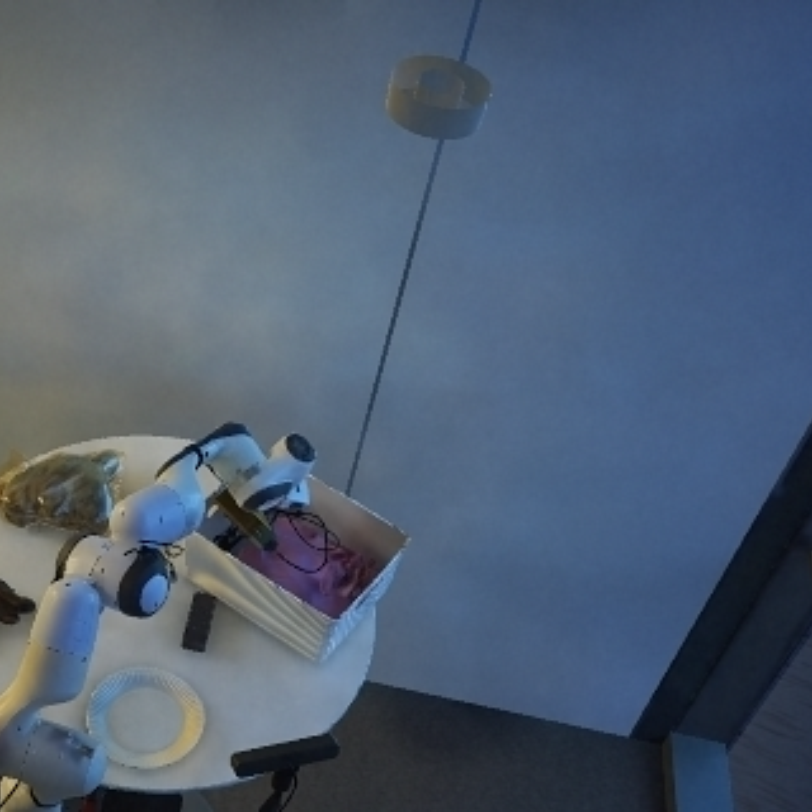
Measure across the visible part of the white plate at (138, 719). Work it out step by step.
Actual size ≈ 22.7 cm
Opposite edges: (86, 718), (205, 718)
Apparent size = 205 − 86 = 119 px
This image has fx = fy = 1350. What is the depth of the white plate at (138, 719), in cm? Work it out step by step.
Distance from the camera = focal length × actual size ÷ apparent size = 1350 × 22.7 ÷ 119 = 257.5 cm
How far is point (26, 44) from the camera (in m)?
2.772
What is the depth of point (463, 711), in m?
3.983
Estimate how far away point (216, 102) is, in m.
2.785
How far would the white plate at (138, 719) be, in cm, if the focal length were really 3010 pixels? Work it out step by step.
Distance from the camera = focal length × actual size ÷ apparent size = 3010 × 22.7 ÷ 119 = 574.2 cm
